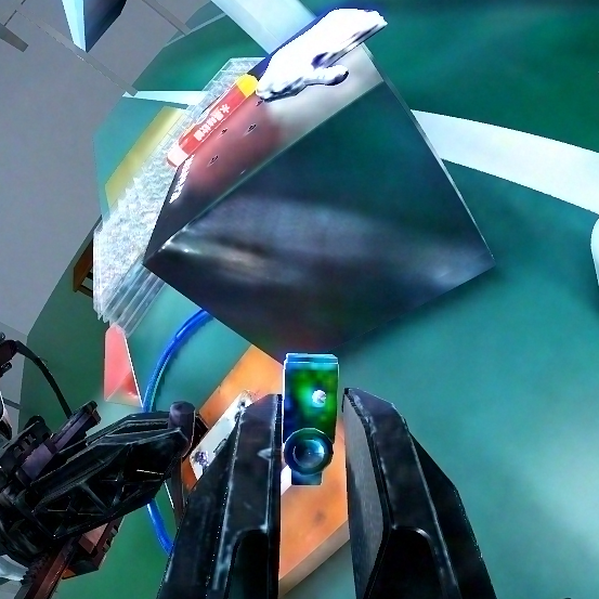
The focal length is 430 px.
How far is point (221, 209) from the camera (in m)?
0.183
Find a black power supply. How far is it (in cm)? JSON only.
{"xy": [297, 215], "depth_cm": 18.5}
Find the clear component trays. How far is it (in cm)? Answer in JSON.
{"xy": [141, 288], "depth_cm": 51.0}
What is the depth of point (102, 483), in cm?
12.4
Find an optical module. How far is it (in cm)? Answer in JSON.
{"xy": [315, 389], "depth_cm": 9.8}
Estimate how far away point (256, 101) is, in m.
0.240
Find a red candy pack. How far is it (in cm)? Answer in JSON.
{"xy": [196, 132], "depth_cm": 26.2}
